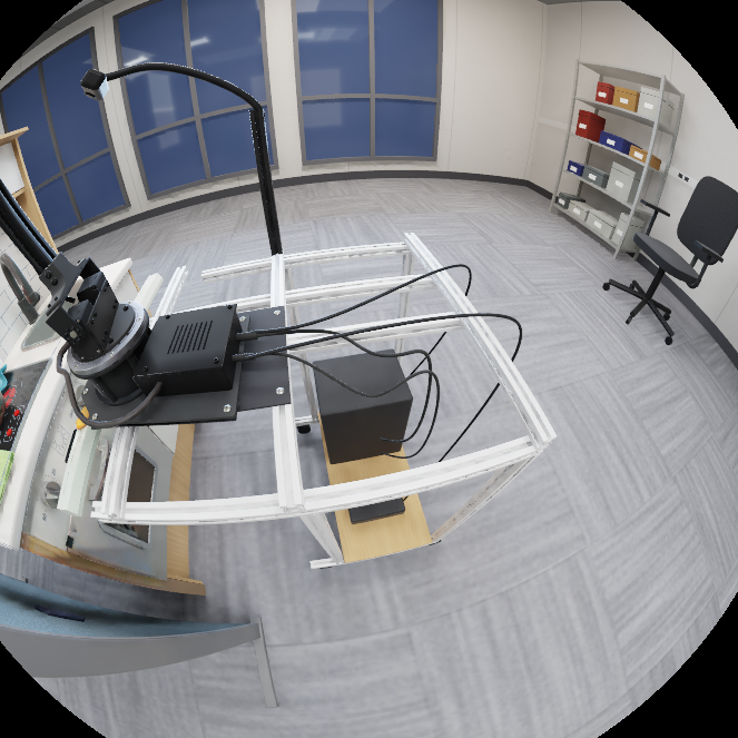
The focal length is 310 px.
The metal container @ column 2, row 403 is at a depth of 23.7 centimetres.
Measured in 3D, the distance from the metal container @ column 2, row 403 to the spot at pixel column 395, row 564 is 94.5 centimetres.
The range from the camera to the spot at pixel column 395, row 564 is 72.5 centimetres.
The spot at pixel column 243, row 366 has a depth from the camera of 32.7 centimetres.
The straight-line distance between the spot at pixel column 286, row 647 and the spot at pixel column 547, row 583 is 74.0 centimetres.
